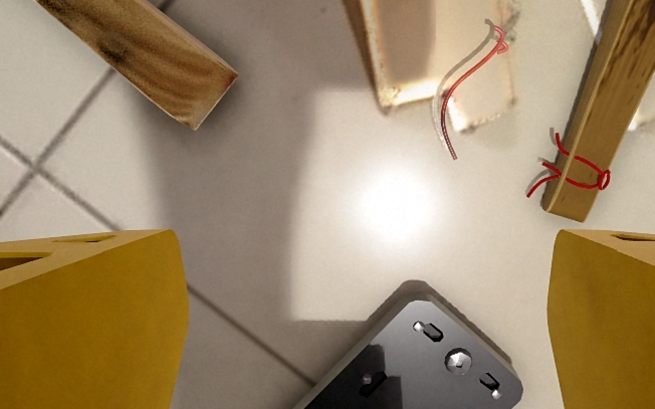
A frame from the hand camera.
Depth-wise, the surface at x=172, y=307 or the surface at x=369, y=348: which comes first? Tell me briefly.
The surface at x=172, y=307 is in front.
How far is the surface at x=113, y=242 from where the picture was taken? Measure in cm. Tell me briefly.
6.6cm from the camera.
The surface at x=161, y=84 is how far from the camera? Measure in cm. Tell me briefly.
It's about 23.1cm away.
Give the depth of the surface at x=588, y=339 relative to the camera. Measure in cm. Tell me briefly.
6.4cm.
